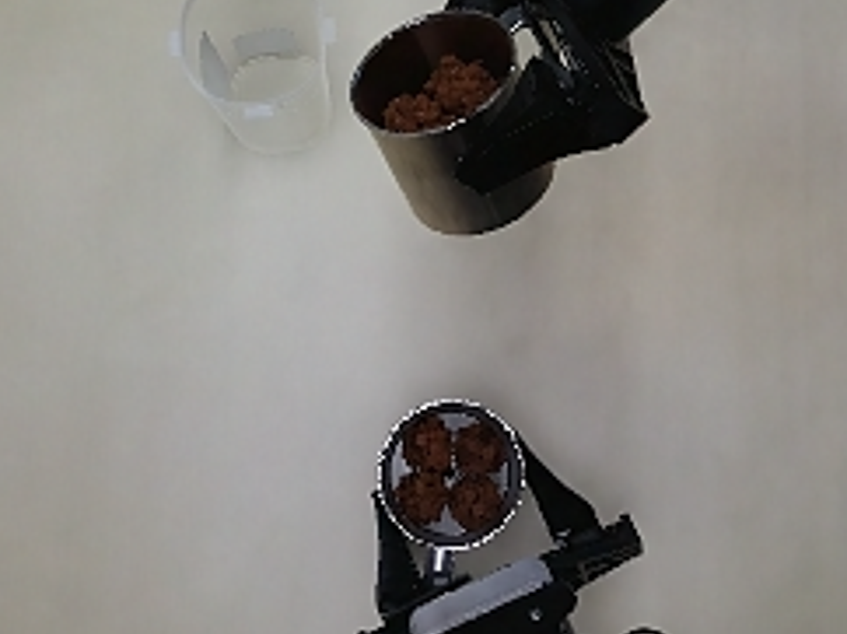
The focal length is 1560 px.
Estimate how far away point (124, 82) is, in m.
0.999
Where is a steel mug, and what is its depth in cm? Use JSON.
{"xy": [439, 152], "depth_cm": 72.4}
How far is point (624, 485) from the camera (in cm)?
95.5
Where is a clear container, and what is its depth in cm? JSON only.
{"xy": [243, 12], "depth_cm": 90.5}
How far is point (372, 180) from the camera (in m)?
0.989
